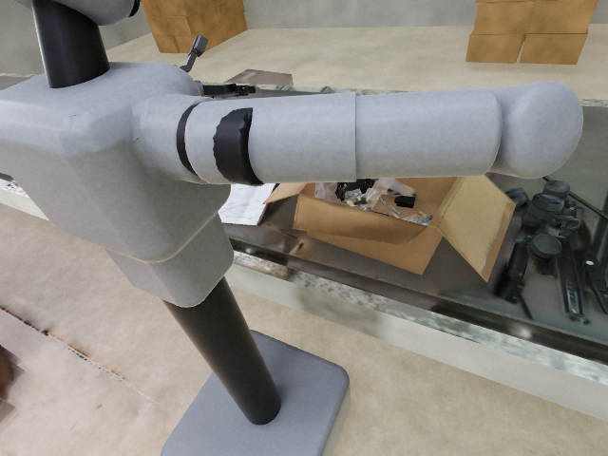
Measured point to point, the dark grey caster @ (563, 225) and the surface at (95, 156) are 81 centimetres apart.
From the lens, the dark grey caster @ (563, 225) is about 68 centimetres away.
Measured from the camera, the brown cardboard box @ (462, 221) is 66 centimetres away.
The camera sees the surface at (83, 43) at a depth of 40 centimetres.
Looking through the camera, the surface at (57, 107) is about 36 centimetres away.
